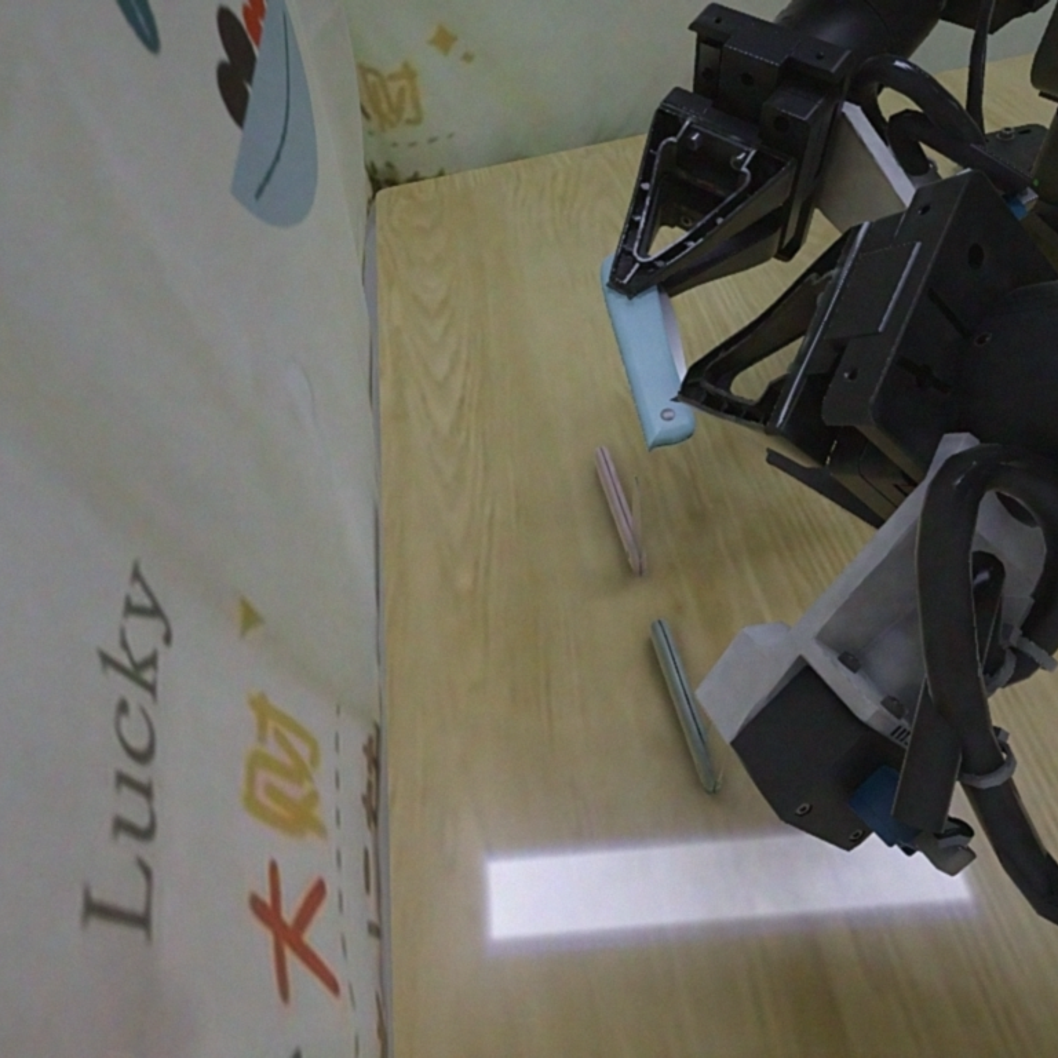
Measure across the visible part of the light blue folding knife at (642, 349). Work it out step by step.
True span ≈ 2.4 cm
Edges: (621, 355), (680, 339)
Span in the image = √((680 - 621)² + (355 - 339)²) = 61 px
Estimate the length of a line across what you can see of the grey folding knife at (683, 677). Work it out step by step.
True span ≈ 9.1 cm
Edges: (663, 618), (721, 783)
Span in the image = √((721 - 663)² + (783 - 618)²) = 175 px
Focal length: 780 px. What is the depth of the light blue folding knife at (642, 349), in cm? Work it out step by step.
Distance from the camera = focal length · true span / span in the image = 780 · 2.4 / 61 = 30.7 cm
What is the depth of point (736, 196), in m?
0.30
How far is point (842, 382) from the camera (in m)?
0.17
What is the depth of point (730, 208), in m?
0.31
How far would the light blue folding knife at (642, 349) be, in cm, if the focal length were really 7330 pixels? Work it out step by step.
Distance from the camera = focal length · true span / span in the image = 7330 · 2.4 / 61 = 288.4 cm
